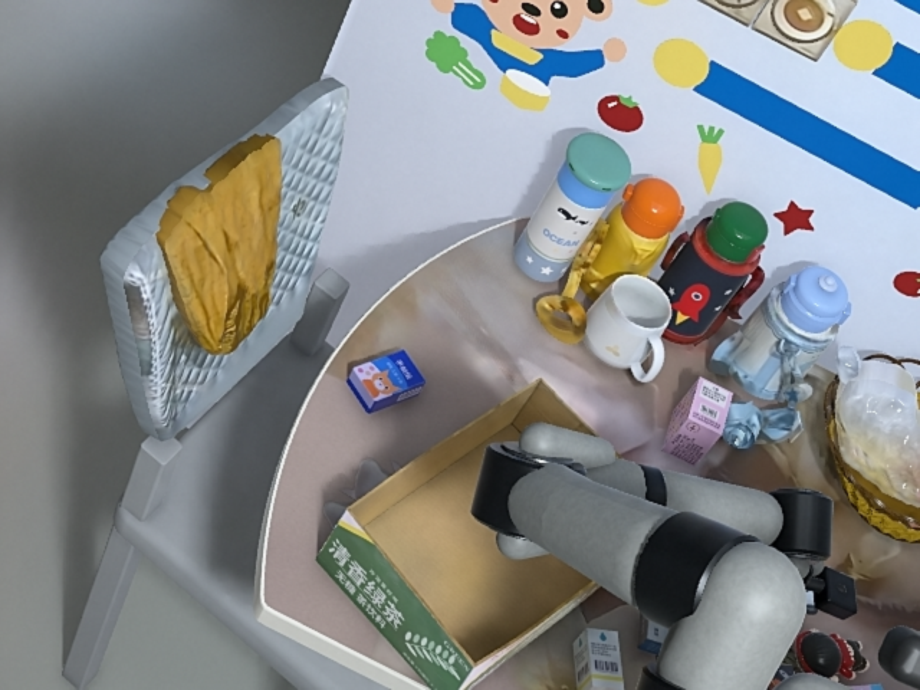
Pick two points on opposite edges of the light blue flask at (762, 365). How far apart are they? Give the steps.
Real span ≈ 11.0 cm
Endpoints: (716, 349), (803, 380)
Span in pixels = √((803 − 716)² + (380 − 349)²) = 92 px
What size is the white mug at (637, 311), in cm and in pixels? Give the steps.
Real span ≈ 11.1 cm
Endpoints: (611, 366), (652, 281)
Span in pixels = √((652 − 611)² + (366 − 281)²) = 94 px
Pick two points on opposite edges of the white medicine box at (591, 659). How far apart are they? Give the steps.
Real span ≈ 4.8 cm
Endpoints: (575, 659), (620, 659)
Span in pixels = 620 − 575 = 45 px
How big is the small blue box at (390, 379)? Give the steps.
Real span ≈ 7.7 cm
Endpoints: (353, 393), (418, 369)
Span in pixels = √((418 − 353)² + (393 − 369)²) = 69 px
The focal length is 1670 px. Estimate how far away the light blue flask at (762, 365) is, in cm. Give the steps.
Depth = focal length × real span / span in pixels = 1670 × 11.0 / 92 = 199.7 cm
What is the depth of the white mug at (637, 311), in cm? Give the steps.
Depth = focal length × real span / span in pixels = 1670 × 11.1 / 94 = 197.2 cm
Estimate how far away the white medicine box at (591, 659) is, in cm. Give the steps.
Depth = focal length × real span / span in pixels = 1670 × 4.8 / 45 = 178.1 cm
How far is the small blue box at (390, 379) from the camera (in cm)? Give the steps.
Depth = focal length × real span / span in pixels = 1670 × 7.7 / 69 = 186.4 cm
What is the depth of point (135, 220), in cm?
172.0
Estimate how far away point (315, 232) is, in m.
1.994
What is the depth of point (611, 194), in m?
1.914
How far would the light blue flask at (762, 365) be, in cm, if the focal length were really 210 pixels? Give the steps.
Depth = focal length × real span / span in pixels = 210 × 11.0 / 92 = 25.1 cm
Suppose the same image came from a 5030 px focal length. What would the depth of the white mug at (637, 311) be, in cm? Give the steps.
Depth = focal length × real span / span in pixels = 5030 × 11.1 / 94 = 594.0 cm
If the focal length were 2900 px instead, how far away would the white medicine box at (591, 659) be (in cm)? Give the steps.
Depth = focal length × real span / span in pixels = 2900 × 4.8 / 45 = 309.3 cm
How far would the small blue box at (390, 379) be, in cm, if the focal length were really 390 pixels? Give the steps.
Depth = focal length × real span / span in pixels = 390 × 7.7 / 69 = 43.5 cm
